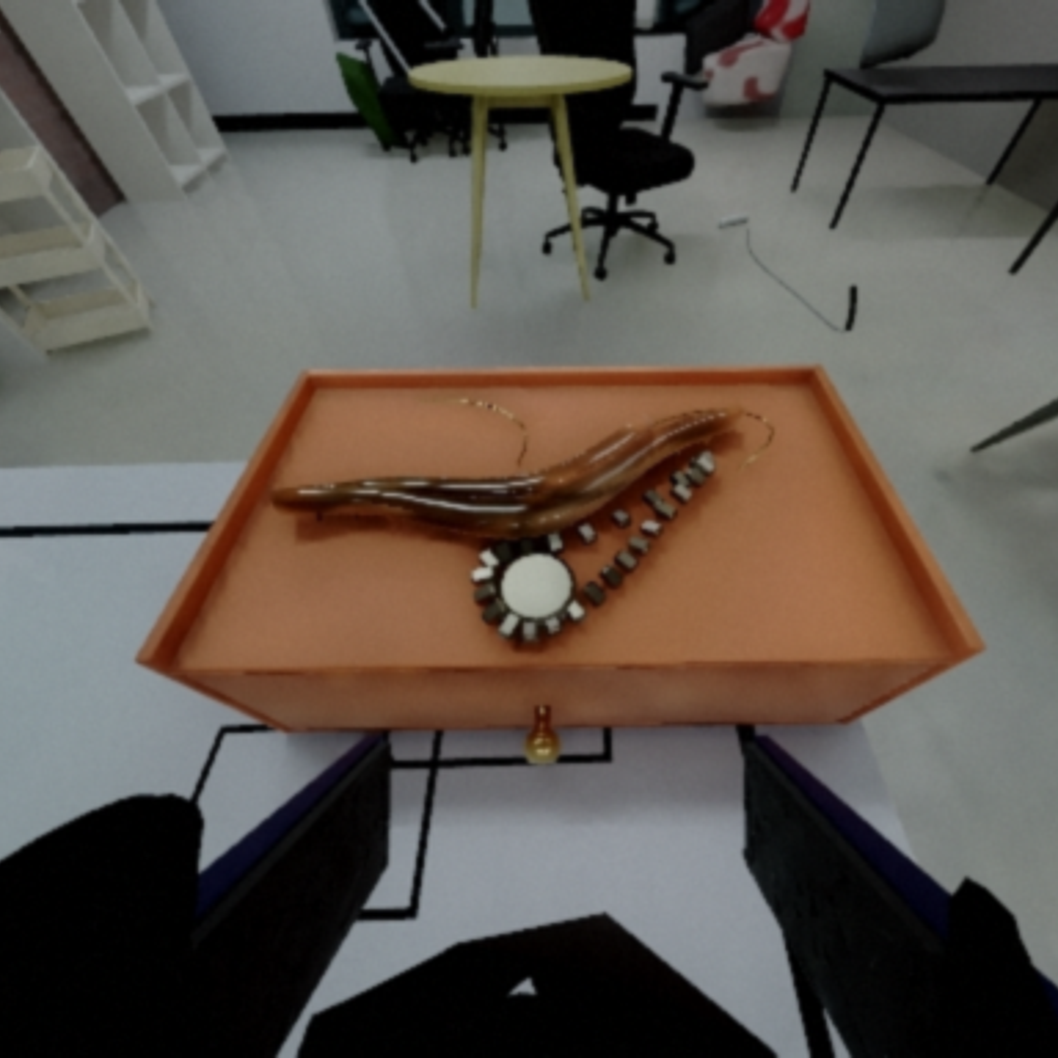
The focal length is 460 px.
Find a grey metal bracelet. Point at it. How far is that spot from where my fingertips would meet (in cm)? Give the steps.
Where the fingertips would meet: at (567, 801), depth ≈ 9.6 cm
Grey metal bracelet: at (522, 596), depth ≈ 14.2 cm
Forward = object depth - fingertip depth = 14.2 - 9.6 = 4.6 cm
Right of the fingertips ≈ -1.5 cm
Down from the fingertips ≈ -3.6 cm
Total distance = √(forward² + right² + down²) = √(4.6² + (-1.5)² + (-3.6)²) = 6.0 cm
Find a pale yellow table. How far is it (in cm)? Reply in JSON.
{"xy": [552, 86], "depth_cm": 138.1}
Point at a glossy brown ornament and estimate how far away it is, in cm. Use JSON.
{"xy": [549, 489], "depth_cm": 15.5}
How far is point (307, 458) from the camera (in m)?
0.190
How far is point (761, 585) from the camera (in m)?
0.153
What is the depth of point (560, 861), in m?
0.170
